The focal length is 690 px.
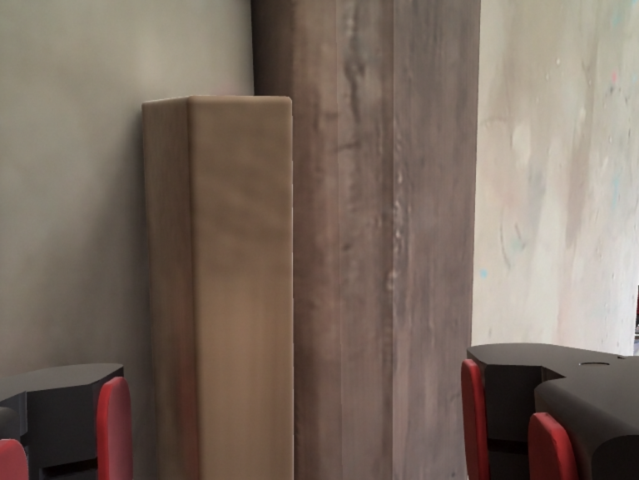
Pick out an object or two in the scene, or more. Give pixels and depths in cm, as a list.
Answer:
- brown plank (235, 221): 16.9 cm

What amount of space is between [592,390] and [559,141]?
43.9 cm

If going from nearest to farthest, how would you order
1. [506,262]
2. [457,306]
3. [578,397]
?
[578,397] → [457,306] → [506,262]

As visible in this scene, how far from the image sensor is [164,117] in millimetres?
195

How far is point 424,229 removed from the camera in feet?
1.00

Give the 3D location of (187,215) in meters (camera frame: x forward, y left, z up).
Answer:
(0.170, 0.032, 0.006)

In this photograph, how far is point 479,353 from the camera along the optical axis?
18.5cm

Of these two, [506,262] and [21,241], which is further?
[506,262]

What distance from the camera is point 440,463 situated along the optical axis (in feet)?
1.12

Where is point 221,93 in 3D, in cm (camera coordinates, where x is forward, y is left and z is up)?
(27.4, 3.9, 5.8)

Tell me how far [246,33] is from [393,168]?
3.17 inches

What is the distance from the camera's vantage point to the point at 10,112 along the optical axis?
21.4 centimetres

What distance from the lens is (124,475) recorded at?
18.2cm

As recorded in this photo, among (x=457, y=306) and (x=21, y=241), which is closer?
(x=21, y=241)

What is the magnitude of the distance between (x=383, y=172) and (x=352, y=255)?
0.117ft

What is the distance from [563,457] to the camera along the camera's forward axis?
0.318 ft

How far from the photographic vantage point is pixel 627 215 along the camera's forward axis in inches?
25.87

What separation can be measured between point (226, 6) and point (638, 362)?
0.658ft
